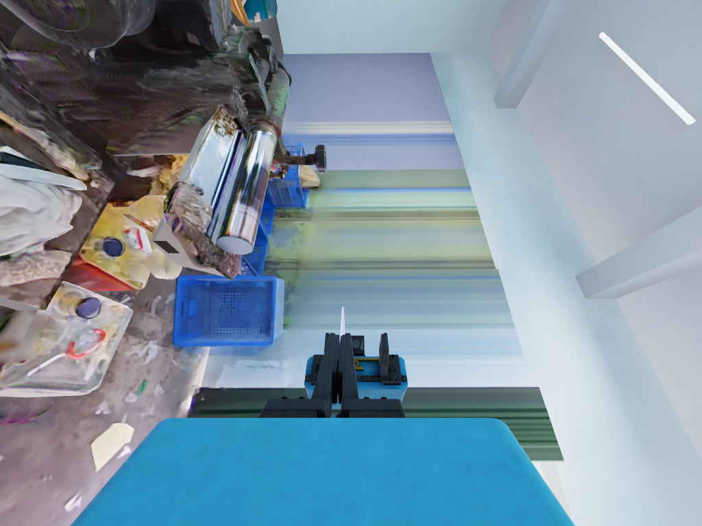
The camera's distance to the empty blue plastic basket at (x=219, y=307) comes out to 1857 millimeters.
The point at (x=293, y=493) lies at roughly 75 millimeters from the camera.
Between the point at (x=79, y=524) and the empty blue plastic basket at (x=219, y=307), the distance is 2013 millimeters.
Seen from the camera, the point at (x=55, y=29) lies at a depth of 240 millimeters.
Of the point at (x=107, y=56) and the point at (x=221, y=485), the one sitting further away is the point at (x=107, y=56).
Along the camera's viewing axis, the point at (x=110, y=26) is 236 millimeters out.
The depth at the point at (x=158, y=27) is 287 millimeters.
